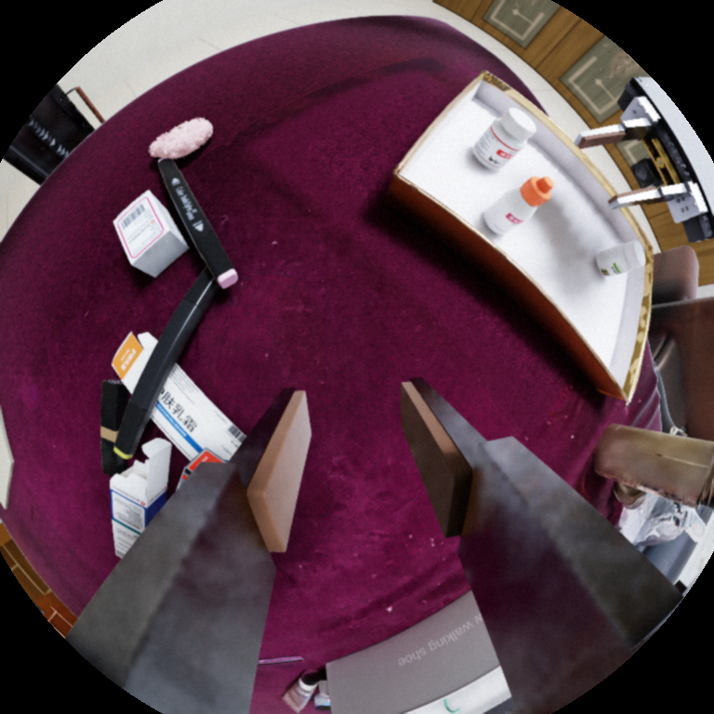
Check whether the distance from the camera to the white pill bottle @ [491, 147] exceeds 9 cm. yes
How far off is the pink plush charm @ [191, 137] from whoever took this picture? 14.5 cm
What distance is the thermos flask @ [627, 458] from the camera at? 18.1 cm
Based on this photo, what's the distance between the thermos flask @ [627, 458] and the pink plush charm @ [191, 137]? 50.0 cm
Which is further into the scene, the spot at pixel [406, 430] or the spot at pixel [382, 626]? the spot at pixel [382, 626]
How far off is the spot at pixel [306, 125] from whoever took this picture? 18.2 cm
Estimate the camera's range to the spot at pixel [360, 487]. 18.7 cm
